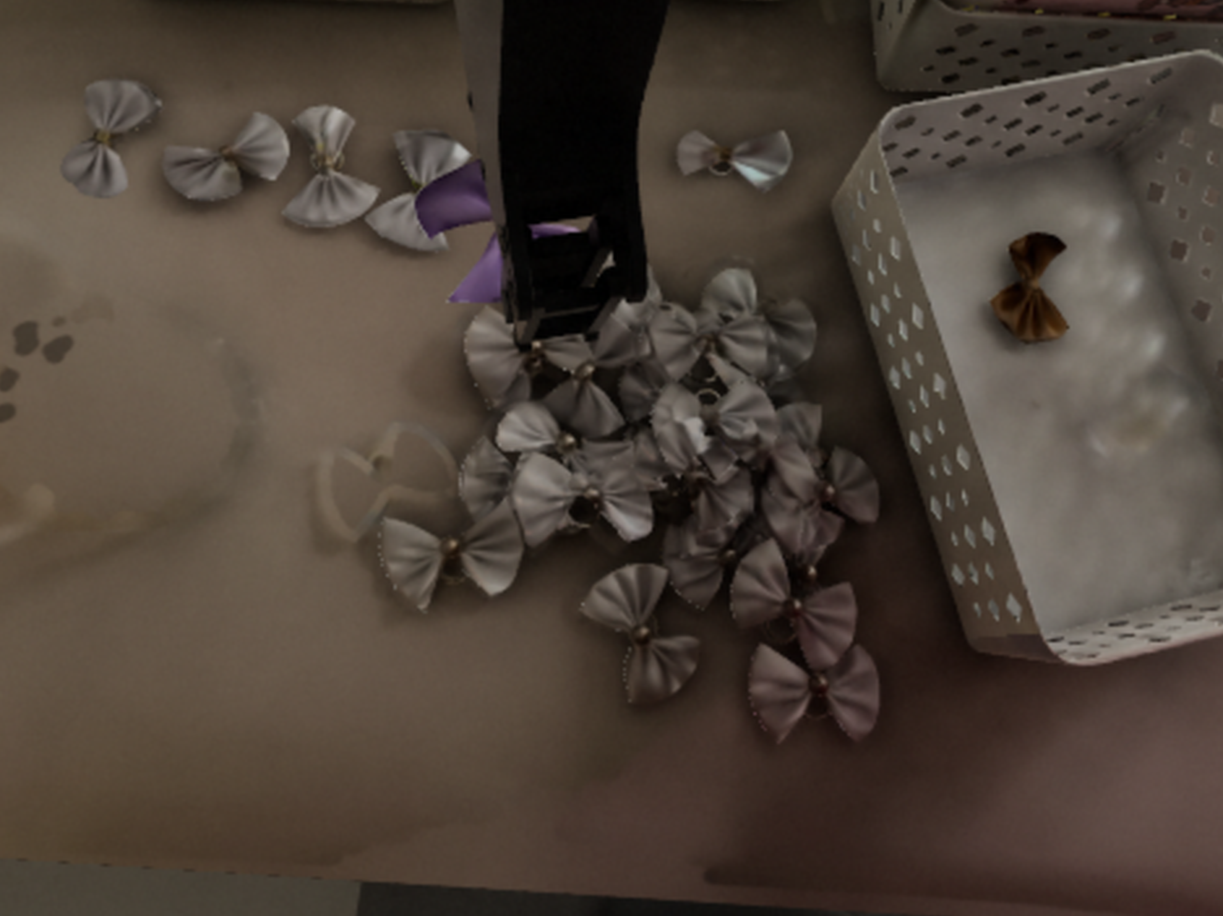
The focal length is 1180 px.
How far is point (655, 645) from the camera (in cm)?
39.1
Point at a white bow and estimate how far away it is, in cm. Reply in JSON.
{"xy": [332, 129], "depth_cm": 43.0}
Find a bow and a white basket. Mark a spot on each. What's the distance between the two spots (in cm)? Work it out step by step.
Bow: pixel (533, 476), depth: about 39.0 cm
White basket: pixel (1143, 431), depth: about 42.6 cm
Difference across the image: about 22.1 cm
Depth difference = 42.6 - 39.0 = 3.6 cm
Straight-line distance = sqrt(difference across the image^2 + depth difference^2) = sqrt(22.1^2 + 3.6^2) = 22.4 cm
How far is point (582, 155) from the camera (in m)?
0.208
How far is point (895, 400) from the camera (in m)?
0.417
